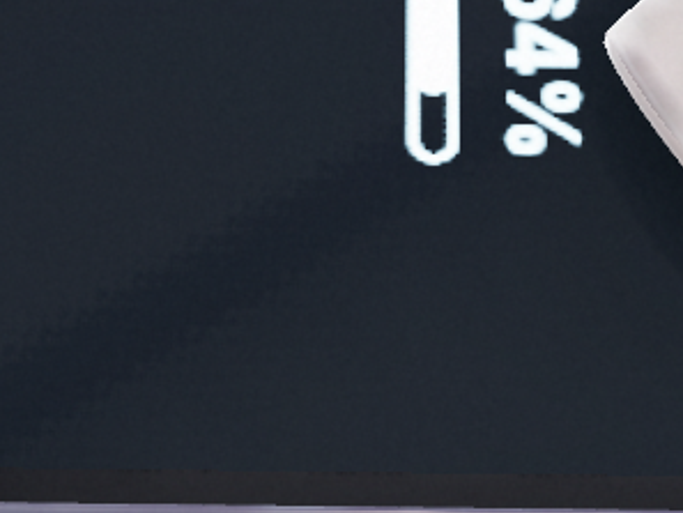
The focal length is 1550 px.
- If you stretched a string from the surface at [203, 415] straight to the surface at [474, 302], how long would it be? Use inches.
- 0.9 inches
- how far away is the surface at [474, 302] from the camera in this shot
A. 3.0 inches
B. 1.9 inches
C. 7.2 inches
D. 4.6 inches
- D
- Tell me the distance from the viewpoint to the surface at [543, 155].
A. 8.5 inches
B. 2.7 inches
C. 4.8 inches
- C
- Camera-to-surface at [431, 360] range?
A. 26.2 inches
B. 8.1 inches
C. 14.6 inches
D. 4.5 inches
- D
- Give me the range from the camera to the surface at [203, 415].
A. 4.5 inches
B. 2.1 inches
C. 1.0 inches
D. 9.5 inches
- A
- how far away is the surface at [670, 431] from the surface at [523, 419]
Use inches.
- 0.4 inches
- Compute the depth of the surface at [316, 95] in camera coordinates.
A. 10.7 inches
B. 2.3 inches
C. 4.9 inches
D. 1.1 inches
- C
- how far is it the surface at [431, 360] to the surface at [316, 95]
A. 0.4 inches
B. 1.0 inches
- B
